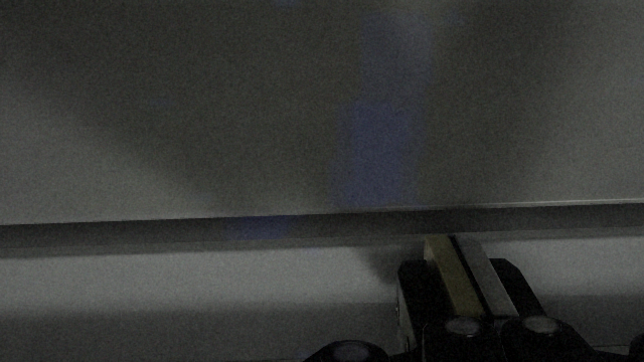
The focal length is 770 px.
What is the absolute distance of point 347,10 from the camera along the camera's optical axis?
0.15m

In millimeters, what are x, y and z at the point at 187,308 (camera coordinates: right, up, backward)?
(-29, -28, -167)

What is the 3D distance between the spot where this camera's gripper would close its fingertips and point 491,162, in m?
0.03

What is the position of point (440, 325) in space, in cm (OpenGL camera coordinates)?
(1.9, -2.3, -12.1)

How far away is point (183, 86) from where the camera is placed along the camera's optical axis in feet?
0.49

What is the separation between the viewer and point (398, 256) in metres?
0.17

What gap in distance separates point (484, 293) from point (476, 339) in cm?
2.0

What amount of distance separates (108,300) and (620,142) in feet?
0.36

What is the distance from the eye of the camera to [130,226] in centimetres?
17.0

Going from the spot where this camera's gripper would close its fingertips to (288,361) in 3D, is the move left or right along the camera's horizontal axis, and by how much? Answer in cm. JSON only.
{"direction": "left", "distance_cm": 3.4}

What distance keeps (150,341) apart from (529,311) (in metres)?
0.08

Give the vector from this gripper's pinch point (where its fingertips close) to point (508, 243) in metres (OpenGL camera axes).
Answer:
(0.014, 0.007, -0.001)

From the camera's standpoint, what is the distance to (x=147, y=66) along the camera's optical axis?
147 mm

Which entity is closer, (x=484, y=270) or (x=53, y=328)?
(x=484, y=270)

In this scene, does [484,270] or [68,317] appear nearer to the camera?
[484,270]

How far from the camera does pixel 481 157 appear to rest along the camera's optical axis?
153mm

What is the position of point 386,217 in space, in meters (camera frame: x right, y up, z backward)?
(0.015, -0.008, -0.173)

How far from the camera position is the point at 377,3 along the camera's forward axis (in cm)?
14.7

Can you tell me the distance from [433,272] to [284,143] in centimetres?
3.9

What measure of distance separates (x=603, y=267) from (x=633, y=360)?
0.189 feet

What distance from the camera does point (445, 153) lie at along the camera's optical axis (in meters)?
0.15

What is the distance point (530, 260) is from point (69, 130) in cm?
10.0

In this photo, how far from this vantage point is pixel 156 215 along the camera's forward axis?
0.499 feet
